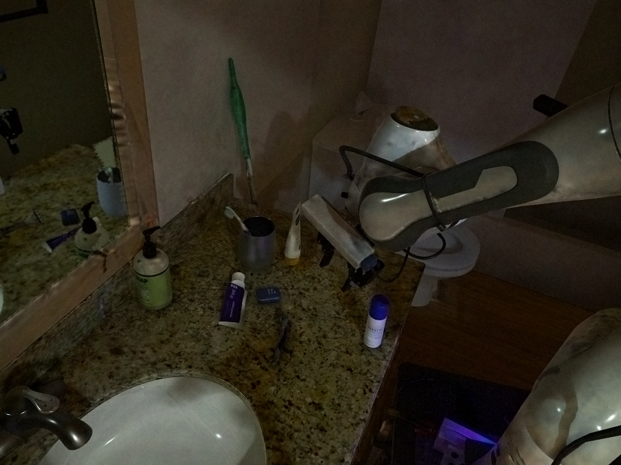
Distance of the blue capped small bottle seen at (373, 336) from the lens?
approximately 95.1 cm
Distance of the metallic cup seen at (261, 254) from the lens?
approximately 106.6 cm
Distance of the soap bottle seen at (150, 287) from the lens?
approximately 94.6 cm
